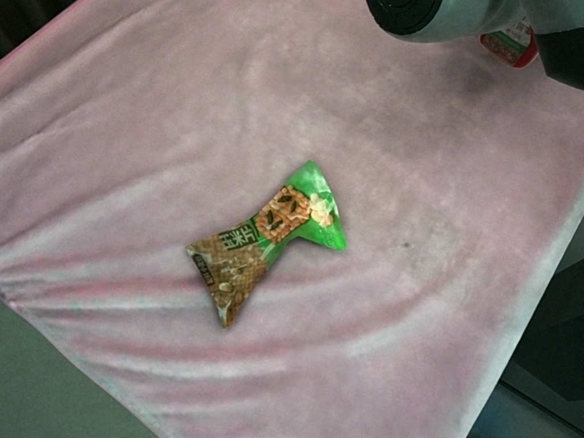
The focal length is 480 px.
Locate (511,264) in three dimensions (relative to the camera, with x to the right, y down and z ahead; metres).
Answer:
(0.255, 0.053, 0.560)

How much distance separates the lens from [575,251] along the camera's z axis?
3.822 ft

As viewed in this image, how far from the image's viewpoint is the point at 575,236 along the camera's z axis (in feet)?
3.87

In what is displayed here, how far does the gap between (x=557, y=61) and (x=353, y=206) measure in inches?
11.95

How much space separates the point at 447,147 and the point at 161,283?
39.1 centimetres

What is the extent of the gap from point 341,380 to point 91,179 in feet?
1.24

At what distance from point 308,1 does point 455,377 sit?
0.55 m

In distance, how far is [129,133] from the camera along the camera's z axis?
0.62 metres

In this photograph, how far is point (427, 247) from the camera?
567 mm

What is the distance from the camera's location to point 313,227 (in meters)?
0.54

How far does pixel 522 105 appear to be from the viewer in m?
0.65

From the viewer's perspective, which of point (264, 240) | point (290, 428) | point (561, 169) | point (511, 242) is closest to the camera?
point (290, 428)

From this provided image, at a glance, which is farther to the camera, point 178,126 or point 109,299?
point 178,126

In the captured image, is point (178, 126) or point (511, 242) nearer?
point (511, 242)

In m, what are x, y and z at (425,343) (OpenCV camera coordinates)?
(0.144, 0.134, 0.522)

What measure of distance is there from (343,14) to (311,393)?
527 millimetres

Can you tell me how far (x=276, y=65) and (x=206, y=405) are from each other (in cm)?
44.4

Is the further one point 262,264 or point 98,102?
point 98,102

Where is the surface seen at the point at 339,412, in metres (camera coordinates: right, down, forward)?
(0.048, 0.197, 0.493)

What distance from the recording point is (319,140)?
24.49 inches

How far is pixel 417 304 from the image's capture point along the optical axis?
0.54m

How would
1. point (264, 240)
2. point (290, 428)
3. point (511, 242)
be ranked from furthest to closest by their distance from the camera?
point (511, 242) > point (264, 240) > point (290, 428)

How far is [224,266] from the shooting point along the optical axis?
0.52 meters
